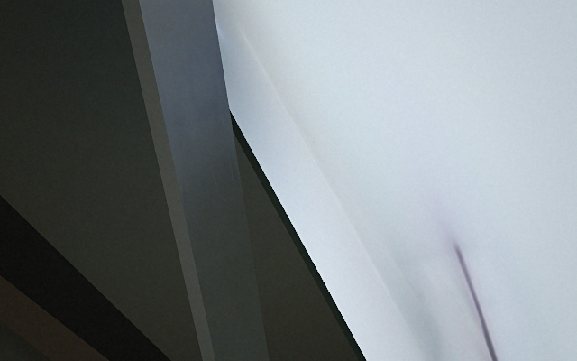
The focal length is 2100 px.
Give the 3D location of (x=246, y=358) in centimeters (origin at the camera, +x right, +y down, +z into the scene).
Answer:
(-3.1, 13.0, 153.4)

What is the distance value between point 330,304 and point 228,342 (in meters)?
0.302

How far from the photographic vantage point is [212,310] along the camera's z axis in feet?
4.738

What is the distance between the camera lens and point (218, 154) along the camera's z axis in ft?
4.180

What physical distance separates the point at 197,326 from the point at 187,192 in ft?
0.827

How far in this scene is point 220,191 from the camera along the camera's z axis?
1.313m

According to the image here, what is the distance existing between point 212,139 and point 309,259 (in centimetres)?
10.3

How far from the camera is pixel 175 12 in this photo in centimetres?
112.9

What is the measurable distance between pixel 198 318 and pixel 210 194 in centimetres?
20.8

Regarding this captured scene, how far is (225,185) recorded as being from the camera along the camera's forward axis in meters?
1.309

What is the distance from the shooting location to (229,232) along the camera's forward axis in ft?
4.469

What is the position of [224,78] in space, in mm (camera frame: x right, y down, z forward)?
(-37, -59, 1206)

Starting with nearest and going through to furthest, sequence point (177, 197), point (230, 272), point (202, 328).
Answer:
point (177, 197) → point (230, 272) → point (202, 328)

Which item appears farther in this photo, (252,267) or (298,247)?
(252,267)

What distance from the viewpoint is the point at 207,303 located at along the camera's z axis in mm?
1432

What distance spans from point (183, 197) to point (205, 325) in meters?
0.203

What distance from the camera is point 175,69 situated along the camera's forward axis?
3.856ft

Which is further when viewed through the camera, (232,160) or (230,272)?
(230,272)

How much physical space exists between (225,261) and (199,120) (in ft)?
0.605

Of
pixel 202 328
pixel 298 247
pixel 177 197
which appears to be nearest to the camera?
pixel 298 247

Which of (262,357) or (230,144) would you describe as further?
(262,357)

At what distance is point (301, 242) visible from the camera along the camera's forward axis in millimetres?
1209

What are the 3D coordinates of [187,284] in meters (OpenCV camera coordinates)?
(-0.071, 0.073, 1.471)
